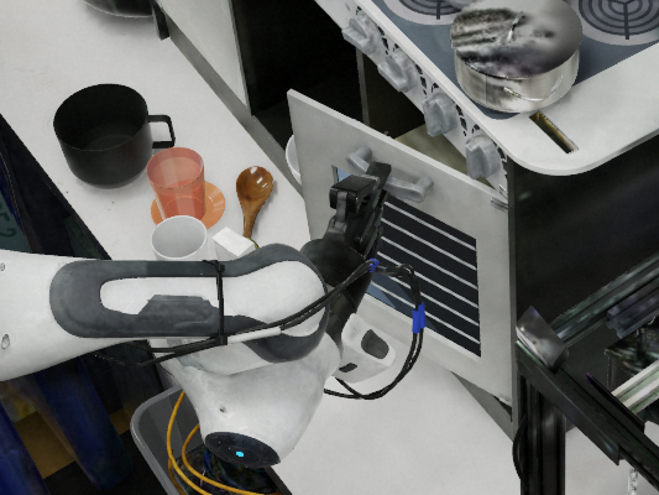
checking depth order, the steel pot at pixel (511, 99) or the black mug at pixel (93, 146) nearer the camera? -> The steel pot
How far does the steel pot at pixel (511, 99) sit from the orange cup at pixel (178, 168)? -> Around 76 centimeters
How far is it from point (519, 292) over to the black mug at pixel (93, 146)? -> Around 83 centimeters
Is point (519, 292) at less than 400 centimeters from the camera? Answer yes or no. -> Yes
